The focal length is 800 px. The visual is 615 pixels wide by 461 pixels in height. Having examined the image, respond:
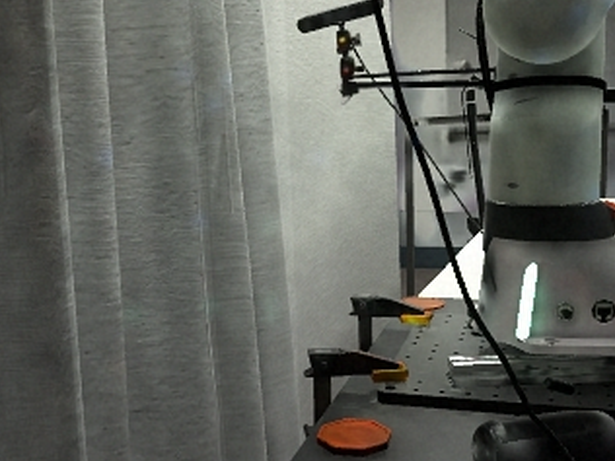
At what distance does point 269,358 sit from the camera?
1.403 m

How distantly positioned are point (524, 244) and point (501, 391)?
149mm

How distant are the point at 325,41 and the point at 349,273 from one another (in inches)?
27.70

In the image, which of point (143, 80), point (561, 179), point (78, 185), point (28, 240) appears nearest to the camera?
point (561, 179)

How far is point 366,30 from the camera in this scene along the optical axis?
8.477 feet

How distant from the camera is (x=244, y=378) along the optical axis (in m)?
1.330

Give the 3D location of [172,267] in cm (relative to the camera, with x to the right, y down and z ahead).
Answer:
(-21.7, 5.9, 127.0)

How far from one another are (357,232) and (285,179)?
0.745 meters

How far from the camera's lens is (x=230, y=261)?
1299mm

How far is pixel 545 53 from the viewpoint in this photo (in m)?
0.745

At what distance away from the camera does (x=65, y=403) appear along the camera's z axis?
0.911 m

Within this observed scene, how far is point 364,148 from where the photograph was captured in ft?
8.503

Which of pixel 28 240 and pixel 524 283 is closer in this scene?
pixel 524 283

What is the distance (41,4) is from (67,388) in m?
0.427

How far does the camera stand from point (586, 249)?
2.633 feet

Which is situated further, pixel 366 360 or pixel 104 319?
pixel 104 319

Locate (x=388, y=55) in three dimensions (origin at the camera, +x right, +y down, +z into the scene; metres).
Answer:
(0.049, -0.108, 0.501)
